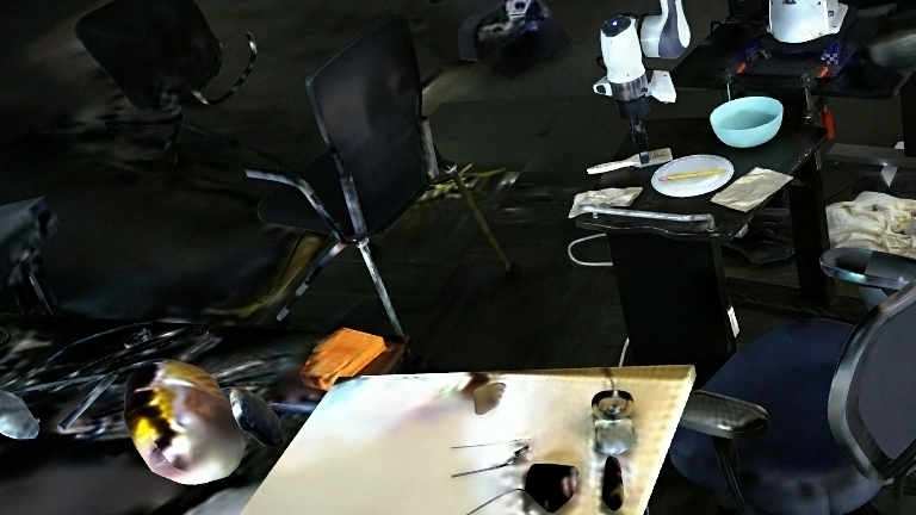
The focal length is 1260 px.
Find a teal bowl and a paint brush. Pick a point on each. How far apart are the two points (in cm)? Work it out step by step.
Teal bowl: at (756, 119), depth ≈ 307.6 cm
Paint brush: at (663, 154), depth ≈ 305.2 cm
Difference across the image ≈ 24.6 cm
Depth difference = 307.6 - 305.2 = 2.4 cm
Straight-line distance = sqrt(difference across the image^2 + depth difference^2) = sqrt(24.6^2 + 2.4^2) = 24.7 cm
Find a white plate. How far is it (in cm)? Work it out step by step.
Pixel: (686, 184)
Edge pixels: (652, 175), (732, 175)
Size in pixels = 732 - 652 = 80 px
Real size ≈ 19.0 cm
Distance = focal length * real size / size in pixels = 1260 * 19.0 / 80 = 299.2 cm
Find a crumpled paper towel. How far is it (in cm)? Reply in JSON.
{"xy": [738, 196], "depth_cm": 282.0}
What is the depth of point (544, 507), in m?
2.061
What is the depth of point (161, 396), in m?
2.620
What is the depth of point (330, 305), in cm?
424.4
